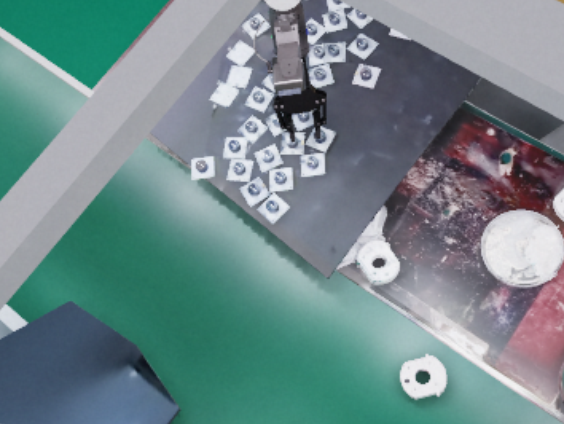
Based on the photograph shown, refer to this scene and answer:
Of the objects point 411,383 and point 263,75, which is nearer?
point 411,383

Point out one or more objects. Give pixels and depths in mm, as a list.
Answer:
- dark gray sheet (383, 128): 1512 mm

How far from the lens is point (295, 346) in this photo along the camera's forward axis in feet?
4.823

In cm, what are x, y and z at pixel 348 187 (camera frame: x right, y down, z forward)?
(11.4, -4.3, 148.4)

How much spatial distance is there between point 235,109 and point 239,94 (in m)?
0.031

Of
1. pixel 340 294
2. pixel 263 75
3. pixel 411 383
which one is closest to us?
pixel 411 383

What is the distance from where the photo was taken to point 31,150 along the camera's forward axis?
170.3cm

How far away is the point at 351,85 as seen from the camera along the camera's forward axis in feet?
5.112

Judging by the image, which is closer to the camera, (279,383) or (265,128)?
(279,383)

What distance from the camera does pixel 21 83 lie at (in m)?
1.765

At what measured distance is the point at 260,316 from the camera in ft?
4.919

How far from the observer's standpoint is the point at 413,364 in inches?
55.11

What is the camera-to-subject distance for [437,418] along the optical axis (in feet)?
4.559

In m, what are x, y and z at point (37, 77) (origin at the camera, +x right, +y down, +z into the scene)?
(-0.509, -0.280, 1.764)

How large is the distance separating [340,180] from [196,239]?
288 millimetres

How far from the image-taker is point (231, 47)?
64.59 inches

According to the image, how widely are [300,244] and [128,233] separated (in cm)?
34.7

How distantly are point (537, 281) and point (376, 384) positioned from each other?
0.312 m
